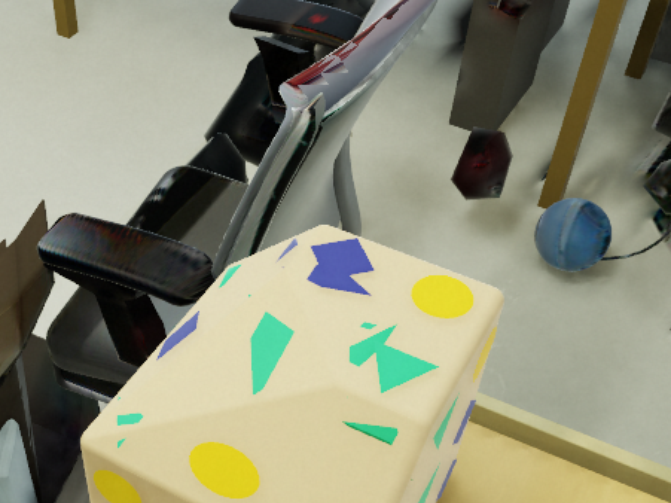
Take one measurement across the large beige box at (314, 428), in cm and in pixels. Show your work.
Actual size ≈ 19.9 cm
Endpoints: (158, 346), (441, 495)
Size in pixels = √((441 − 158)² + (495 − 346)²) = 320 px
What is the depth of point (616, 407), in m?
2.010
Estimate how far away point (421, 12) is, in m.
1.092
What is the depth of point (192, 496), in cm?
53.9
